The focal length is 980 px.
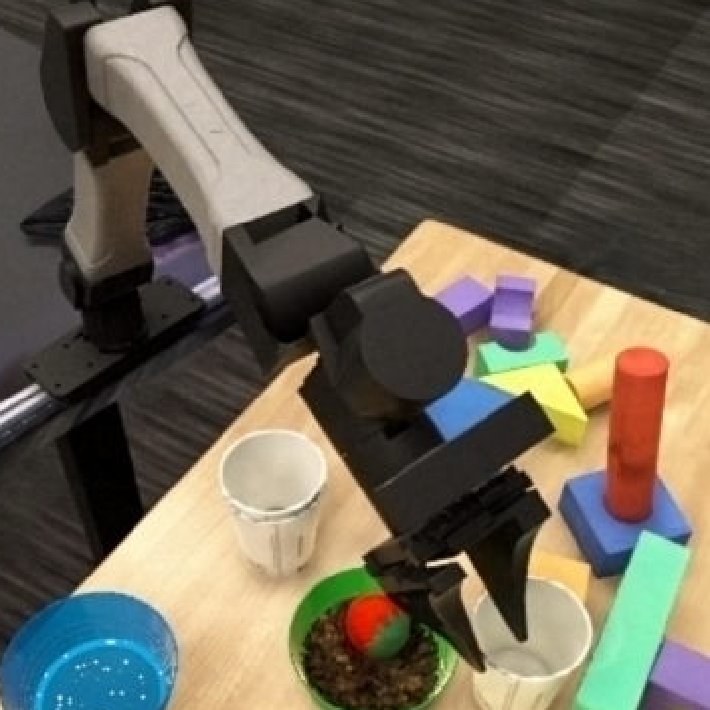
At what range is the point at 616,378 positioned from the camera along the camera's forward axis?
27.34 inches

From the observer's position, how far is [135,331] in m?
1.024

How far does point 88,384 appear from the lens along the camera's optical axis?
1.002 m

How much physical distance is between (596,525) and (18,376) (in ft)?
2.087

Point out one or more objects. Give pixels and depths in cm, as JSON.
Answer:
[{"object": "white cup", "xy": [291, 471], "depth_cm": 75.3}, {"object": "purple block", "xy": [689, 675], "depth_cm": 61.7}, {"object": "long green block", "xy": [655, 578], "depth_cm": 67.1}, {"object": "red cylinder block", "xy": [645, 374], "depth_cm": 67.6}, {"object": "green bowl", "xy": [343, 590], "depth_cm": 71.0}, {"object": "blue bowl", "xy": [64, 691], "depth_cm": 67.7}]

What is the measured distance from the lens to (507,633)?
2.266ft

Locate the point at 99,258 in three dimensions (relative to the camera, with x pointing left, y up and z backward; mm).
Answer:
(228, 85, -883)

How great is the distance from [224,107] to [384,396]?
0.236 meters

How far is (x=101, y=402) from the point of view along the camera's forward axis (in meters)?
1.051

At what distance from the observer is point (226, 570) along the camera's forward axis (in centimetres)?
75.7

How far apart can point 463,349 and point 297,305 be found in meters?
0.106

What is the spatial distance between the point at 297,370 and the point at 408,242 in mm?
224

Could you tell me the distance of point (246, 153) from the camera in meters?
0.593

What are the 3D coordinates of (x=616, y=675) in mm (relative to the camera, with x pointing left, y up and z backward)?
(-169, -208, -617)

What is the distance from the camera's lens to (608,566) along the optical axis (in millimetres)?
744
